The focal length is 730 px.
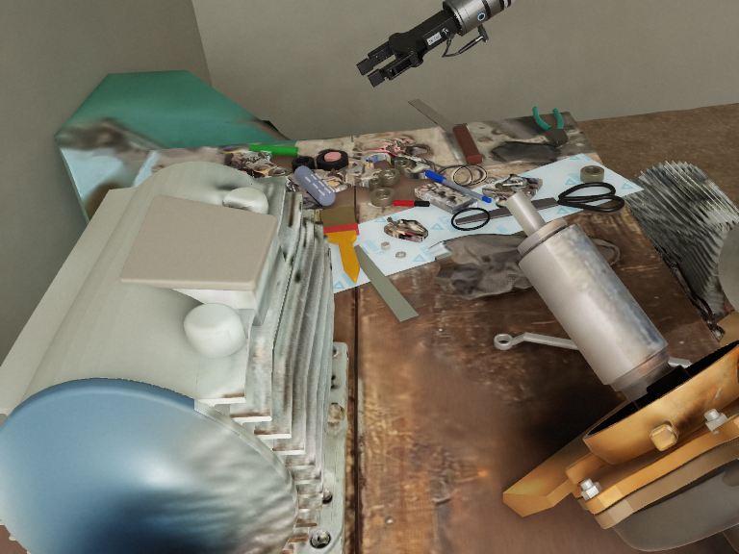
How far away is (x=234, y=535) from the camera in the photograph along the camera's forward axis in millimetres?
534

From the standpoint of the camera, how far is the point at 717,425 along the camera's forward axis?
44.1 centimetres

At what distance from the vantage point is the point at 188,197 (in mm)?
673

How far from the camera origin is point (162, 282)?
0.562 m

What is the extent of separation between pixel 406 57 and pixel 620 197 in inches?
14.07

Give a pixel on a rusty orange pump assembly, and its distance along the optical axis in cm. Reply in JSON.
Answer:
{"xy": [688, 448], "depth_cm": 45.6}

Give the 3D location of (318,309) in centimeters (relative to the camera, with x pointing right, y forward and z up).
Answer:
(-4.7, 67.7, -3.0)

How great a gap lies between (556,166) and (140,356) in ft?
2.631

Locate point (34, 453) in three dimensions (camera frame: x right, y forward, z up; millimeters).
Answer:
(-222, 486, -117)

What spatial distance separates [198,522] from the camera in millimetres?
527

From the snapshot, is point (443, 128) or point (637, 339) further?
point (443, 128)

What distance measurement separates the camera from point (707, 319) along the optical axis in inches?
78.91

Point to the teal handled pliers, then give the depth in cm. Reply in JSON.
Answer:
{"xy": [555, 133], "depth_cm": 121.0}

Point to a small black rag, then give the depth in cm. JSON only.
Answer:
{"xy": [534, 154], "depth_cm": 114.8}

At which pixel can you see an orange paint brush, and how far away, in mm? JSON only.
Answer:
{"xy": [341, 223], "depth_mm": 1040}

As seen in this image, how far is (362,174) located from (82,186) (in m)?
0.714

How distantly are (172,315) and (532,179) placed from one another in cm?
68.4

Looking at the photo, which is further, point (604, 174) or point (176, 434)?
point (604, 174)

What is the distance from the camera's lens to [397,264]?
3.121 feet

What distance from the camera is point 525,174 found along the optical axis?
111.9 cm
